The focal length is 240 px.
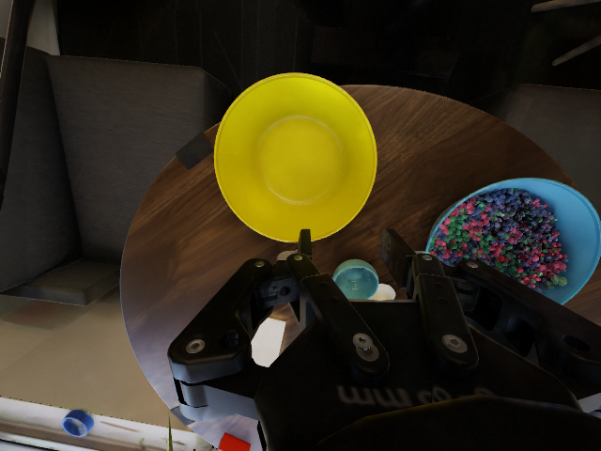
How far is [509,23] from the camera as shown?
107.6 centimetres

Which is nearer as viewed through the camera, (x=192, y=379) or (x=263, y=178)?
(x=192, y=379)

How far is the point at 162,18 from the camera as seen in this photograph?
1191 mm

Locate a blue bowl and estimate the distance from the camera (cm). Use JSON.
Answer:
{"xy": [583, 245], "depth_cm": 26.2}

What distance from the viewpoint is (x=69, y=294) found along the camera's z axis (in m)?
1.000

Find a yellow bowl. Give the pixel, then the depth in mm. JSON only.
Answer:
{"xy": [285, 177], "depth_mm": 326}

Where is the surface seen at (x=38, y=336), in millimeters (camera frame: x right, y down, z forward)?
(-1190, 505, 1102)

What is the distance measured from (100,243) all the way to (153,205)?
1.115m

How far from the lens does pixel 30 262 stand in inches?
39.54

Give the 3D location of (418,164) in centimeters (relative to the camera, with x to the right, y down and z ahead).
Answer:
(14.9, -7.6, 30.6)

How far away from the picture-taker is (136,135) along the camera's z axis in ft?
3.314

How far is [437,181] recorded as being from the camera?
310 mm

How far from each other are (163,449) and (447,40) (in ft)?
6.275

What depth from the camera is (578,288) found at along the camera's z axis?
266 mm

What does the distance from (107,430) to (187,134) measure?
3.687 feet

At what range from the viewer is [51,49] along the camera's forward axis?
4.057 ft

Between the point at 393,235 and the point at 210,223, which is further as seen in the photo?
the point at 210,223

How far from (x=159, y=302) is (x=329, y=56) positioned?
1150 millimetres

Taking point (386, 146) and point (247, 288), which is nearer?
point (247, 288)
